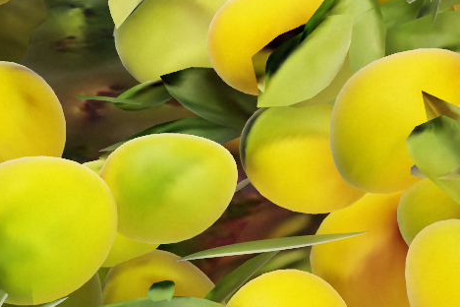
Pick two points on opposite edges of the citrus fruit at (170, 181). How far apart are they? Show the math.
Real size ≈ 3.9 cm
Edges: (156, 133), (189, 239)
Apparent size = √((189 - 156)² + (239 - 133)²) = 111 px
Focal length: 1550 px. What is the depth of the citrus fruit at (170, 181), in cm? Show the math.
Depth = focal length · real size / apparent size = 1550 · 3.9 / 111 = 54.5 cm
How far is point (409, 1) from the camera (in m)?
0.54
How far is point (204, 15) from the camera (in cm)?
64.5
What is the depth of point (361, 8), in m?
0.55
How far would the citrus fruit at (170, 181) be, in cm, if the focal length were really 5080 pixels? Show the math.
Depth = focal length · real size / apparent size = 5080 · 3.9 / 111 = 178.5 cm
